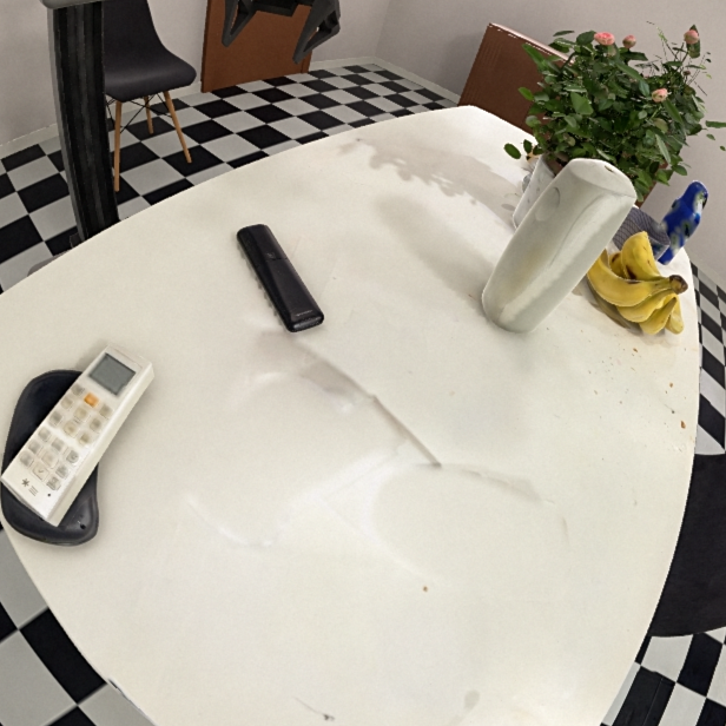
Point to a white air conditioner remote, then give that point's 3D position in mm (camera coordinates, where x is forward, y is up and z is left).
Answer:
(52, 461), at (218, -72, 197)

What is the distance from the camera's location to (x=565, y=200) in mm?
320

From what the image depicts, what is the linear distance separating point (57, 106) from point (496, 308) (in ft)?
2.964

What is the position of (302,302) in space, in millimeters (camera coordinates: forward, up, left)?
(380, 55, 55)

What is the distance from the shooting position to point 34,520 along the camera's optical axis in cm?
21.1

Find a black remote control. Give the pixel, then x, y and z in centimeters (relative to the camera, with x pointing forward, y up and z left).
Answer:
(294, 299), at (37.9, 5.7, 6.3)

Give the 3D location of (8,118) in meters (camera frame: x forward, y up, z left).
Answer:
(1.257, 1.081, 1.707)

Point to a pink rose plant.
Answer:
(598, 96)

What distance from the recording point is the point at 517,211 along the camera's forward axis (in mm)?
559

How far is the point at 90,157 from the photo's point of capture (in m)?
0.685

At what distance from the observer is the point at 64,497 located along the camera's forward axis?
0.700ft

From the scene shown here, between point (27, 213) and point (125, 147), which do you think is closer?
point (27, 213)

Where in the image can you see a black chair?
(142,78)

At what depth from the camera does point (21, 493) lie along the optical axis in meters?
0.200

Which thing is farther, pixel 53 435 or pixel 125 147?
pixel 125 147

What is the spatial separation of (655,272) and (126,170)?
192.9cm

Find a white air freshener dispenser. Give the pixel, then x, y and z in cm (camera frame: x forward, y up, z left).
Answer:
(543, 245), at (35.2, 10.2, -16.7)

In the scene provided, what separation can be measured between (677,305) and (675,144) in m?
0.255

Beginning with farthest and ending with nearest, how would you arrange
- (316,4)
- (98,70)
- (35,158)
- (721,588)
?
(35,158) > (98,70) > (721,588) > (316,4)

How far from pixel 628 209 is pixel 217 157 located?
6.153 feet

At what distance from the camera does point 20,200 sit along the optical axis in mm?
1264

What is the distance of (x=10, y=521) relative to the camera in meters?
0.206
